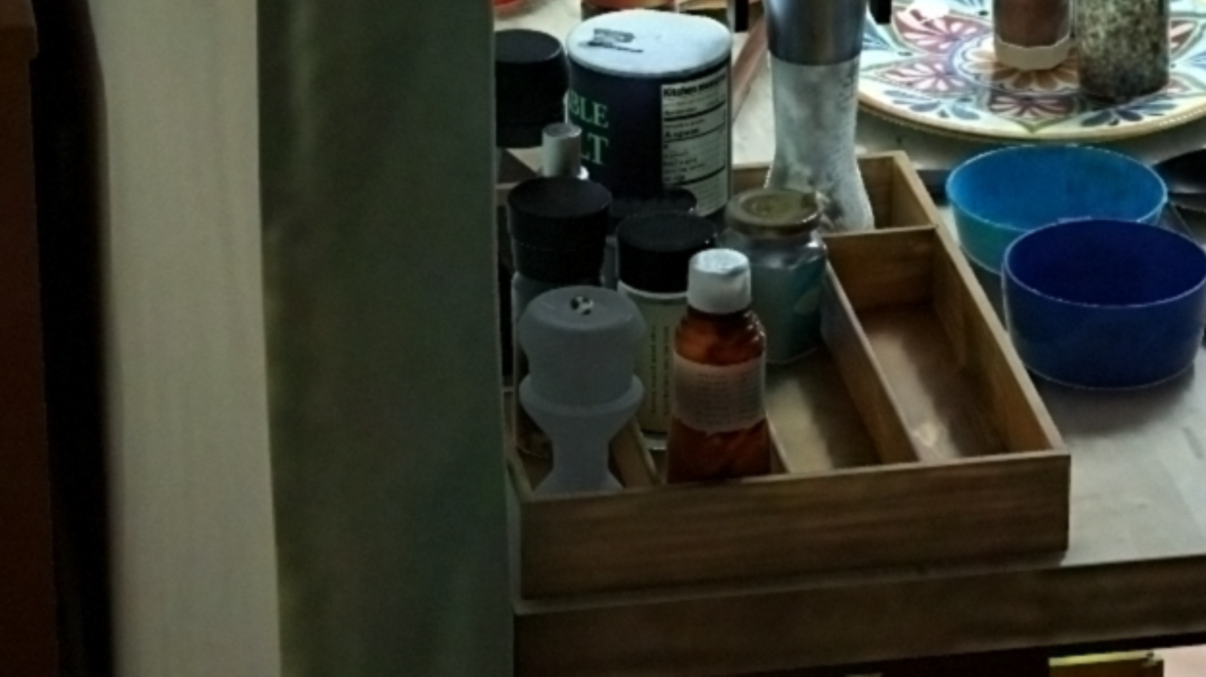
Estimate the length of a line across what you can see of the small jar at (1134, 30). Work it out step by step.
True size ≈ 5.3 cm
Opposite edges: (1075, 30), (1171, 30)
Size in pixels = 1171 − 1075 = 96 px
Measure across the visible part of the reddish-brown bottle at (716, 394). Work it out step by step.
True size ≈ 8.2 cm
Opposite edges: (714, 312), (719, 479)
Size in pixels = √((719 − 714)² + (479 − 312)²) = 167 px
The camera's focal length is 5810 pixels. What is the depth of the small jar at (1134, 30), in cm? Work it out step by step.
Distance = focal length × true size / size in pixels = 5810 × 5.3 / 96 = 320.8 cm
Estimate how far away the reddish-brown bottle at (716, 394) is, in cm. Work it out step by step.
Distance = focal length × true size / size in pixels = 5810 × 8.2 / 167 = 285.3 cm
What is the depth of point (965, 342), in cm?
293.6
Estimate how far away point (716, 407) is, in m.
2.723
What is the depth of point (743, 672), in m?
2.757
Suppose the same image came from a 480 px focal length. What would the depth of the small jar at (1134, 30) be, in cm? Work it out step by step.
Distance = focal length × true size / size in pixels = 480 × 5.3 / 96 = 26.5 cm
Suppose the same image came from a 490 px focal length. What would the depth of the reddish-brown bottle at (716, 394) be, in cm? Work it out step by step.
Distance = focal length × true size / size in pixels = 490 × 8.2 / 167 = 24.1 cm
